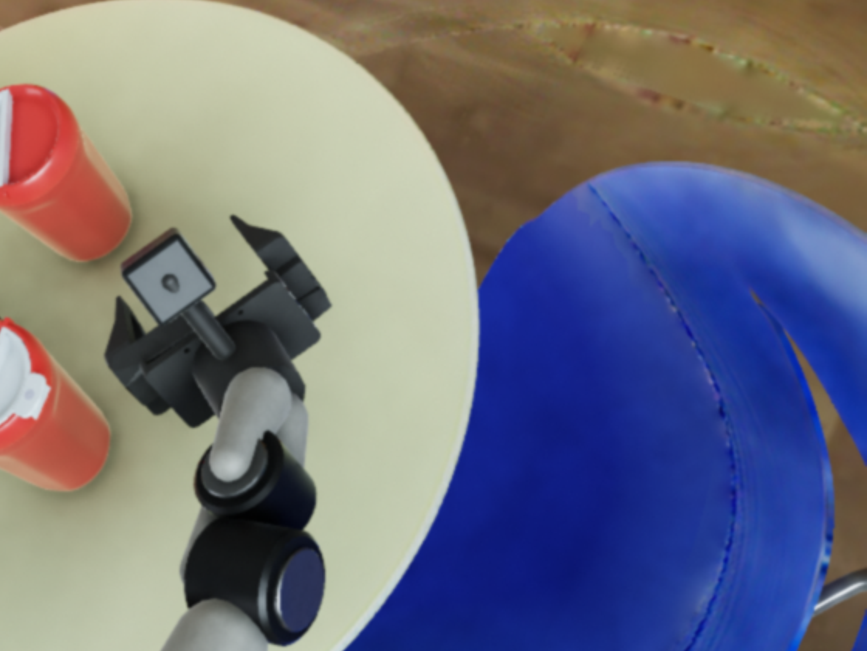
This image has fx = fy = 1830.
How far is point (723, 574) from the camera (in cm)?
138.8
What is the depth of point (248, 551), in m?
0.997
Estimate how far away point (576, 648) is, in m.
1.411
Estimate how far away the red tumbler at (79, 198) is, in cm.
129.9
